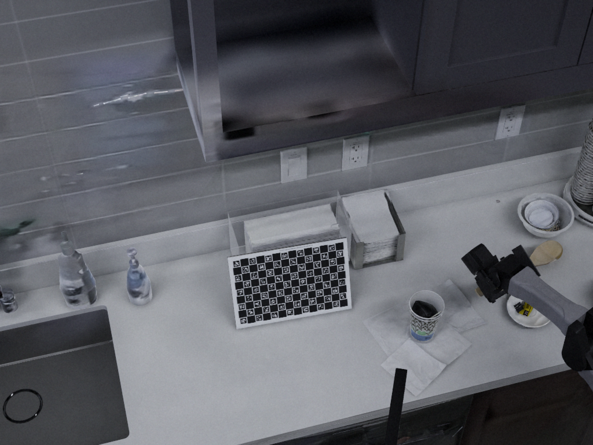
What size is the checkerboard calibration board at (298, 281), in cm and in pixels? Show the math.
Actual size ≈ 30.7 cm
Opposite edges: (231, 292), (349, 273)
Size in pixels = √((349 - 231)² + (292 - 273)²) = 120 px
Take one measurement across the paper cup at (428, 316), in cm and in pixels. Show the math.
Actual size ≈ 7.9 cm
Opposite edges: (410, 316), (441, 316)
Size in pixels = 441 - 410 = 31 px
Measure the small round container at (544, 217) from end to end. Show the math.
Actual size ≈ 9.1 cm
Opposite edges: (524, 214), (558, 214)
Size in pixels = 558 - 524 = 34 px
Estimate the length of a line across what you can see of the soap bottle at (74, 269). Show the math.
Actual size ≈ 7.3 cm
Opposite edges: (59, 276), (86, 264)
Size in pixels = √((86 - 59)² + (276 - 264)²) = 30 px
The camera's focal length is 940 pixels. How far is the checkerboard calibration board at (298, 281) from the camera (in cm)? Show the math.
Depth = focal length · actual size / size in pixels = 940 · 30.7 / 120 = 240.5 cm
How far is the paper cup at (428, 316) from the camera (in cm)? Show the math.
Depth = focal length · actual size / size in pixels = 940 · 7.9 / 31 = 239.5 cm
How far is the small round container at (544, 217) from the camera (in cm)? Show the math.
Depth = focal length · actual size / size in pixels = 940 · 9.1 / 34 = 251.6 cm
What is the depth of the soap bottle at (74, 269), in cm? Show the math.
Depth = focal length · actual size / size in pixels = 940 · 7.3 / 30 = 228.7 cm
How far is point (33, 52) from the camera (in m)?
2.008
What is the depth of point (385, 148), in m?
2.526
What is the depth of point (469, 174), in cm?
267.1
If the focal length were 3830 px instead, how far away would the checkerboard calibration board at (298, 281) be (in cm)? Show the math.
Depth = focal length · actual size / size in pixels = 3830 · 30.7 / 120 = 979.8 cm
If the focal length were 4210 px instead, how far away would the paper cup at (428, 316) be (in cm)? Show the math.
Depth = focal length · actual size / size in pixels = 4210 · 7.9 / 31 = 1072.9 cm
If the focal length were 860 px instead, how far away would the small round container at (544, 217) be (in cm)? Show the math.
Depth = focal length · actual size / size in pixels = 860 · 9.1 / 34 = 230.2 cm
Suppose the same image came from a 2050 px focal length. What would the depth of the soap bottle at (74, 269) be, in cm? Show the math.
Depth = focal length · actual size / size in pixels = 2050 · 7.3 / 30 = 498.8 cm
